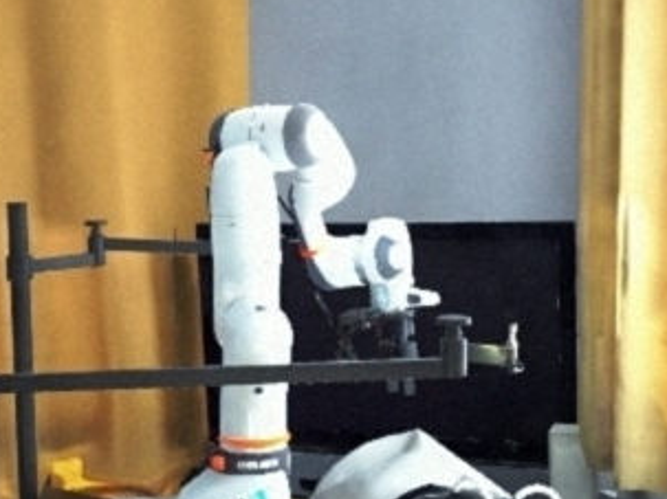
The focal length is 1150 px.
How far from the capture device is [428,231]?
2.876 meters

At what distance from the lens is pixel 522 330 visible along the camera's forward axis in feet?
9.311

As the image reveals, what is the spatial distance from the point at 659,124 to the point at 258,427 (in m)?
1.008

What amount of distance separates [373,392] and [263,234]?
1232 mm

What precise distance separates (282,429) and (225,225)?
0.353m

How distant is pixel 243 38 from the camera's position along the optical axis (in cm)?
329.3

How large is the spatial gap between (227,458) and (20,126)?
5.842ft

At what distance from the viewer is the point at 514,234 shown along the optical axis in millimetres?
2807

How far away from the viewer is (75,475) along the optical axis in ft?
10.879

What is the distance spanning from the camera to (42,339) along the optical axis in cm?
338.4

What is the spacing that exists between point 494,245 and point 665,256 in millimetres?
604

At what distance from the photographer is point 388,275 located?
219.4 centimetres

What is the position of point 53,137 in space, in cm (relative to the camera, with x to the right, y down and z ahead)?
(-79.9, -31.9, 327.4)

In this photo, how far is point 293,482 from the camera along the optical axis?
3007 mm

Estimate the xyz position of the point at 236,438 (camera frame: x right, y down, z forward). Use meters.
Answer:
(-0.159, 0.310, 1.864)

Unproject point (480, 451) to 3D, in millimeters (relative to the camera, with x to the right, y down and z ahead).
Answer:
(372, 514, 2905)

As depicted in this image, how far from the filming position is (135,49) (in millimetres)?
3277
